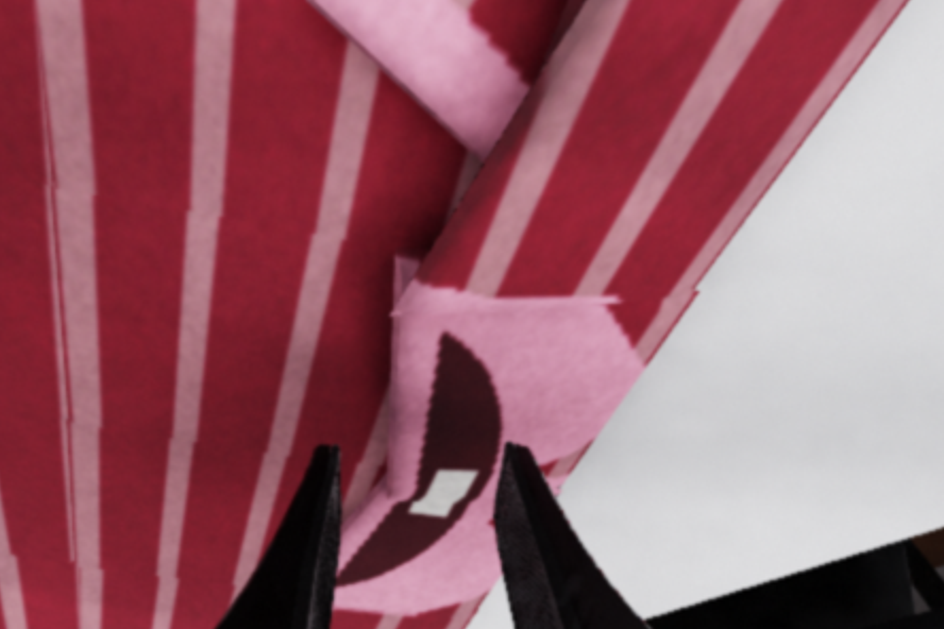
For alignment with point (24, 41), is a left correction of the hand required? Yes.
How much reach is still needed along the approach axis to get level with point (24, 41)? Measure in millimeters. 25mm along the approach axis.
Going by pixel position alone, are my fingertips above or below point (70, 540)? In the shot, the fingertips are above point (70, 540).
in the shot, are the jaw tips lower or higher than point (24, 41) The jaw tips are lower in the shot.
